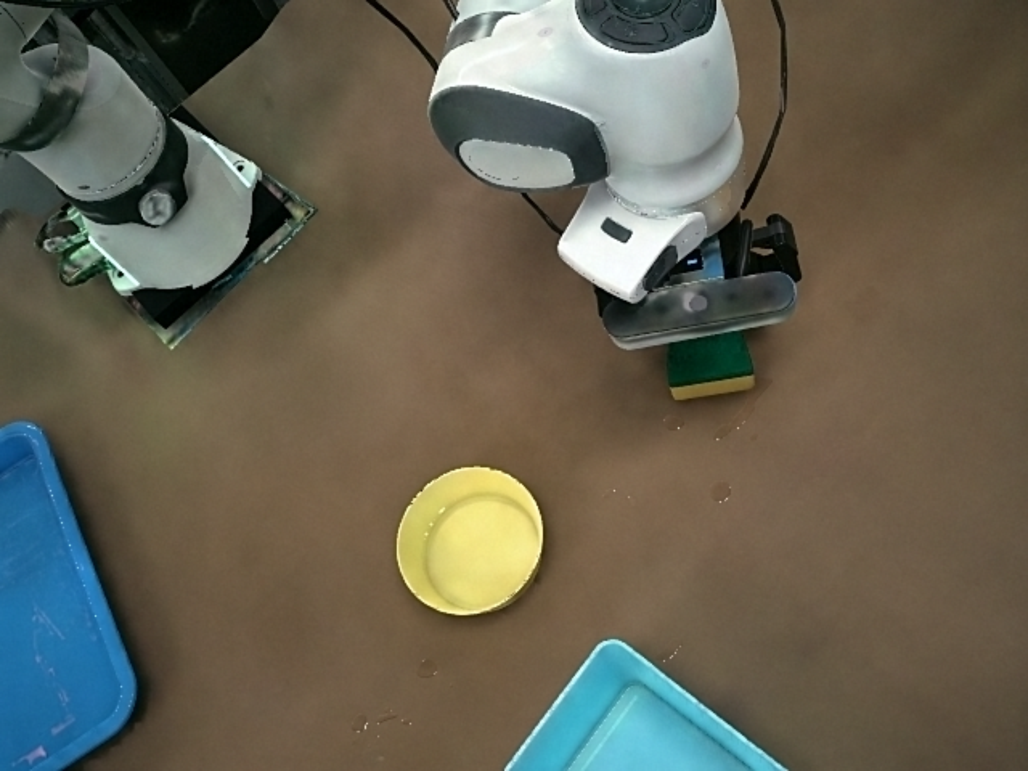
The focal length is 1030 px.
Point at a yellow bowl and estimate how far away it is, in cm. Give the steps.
Pixel: (473, 532)
Edge pixels: (469, 467), (469, 615)
Apparent size = 615 - 467 = 148 px
Physical size: about 11.7 cm
Depth = focal length * physical size / apparent size = 1030 * 11.7 / 148 = 81.4 cm
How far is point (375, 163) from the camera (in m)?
1.053
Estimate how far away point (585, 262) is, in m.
0.651
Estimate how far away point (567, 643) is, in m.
0.809
